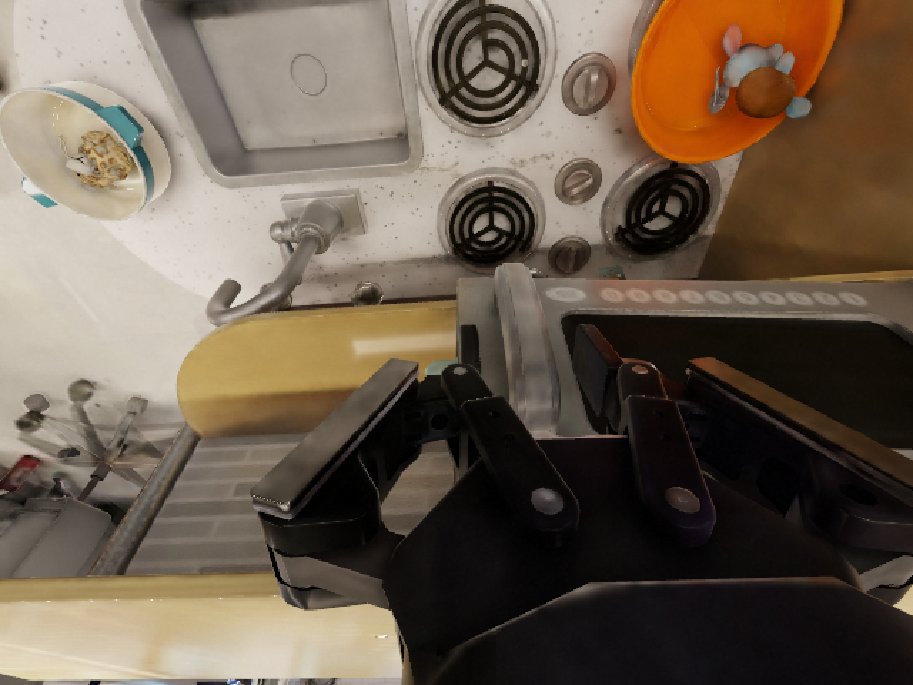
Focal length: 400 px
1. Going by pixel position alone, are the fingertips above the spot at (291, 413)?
Yes.
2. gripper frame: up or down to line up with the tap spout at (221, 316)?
down
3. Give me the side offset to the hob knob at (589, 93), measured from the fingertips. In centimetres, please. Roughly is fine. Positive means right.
10
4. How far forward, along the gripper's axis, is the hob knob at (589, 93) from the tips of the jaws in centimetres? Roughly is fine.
30
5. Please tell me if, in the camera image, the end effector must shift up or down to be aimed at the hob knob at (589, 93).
up
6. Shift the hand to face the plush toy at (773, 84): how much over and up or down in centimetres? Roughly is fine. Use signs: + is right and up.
(23, 12)
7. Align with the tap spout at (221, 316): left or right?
left
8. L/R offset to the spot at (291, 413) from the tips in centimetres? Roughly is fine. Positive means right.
-18
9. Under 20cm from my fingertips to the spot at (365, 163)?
No.
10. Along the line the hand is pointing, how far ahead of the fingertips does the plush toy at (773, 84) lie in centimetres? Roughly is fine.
24
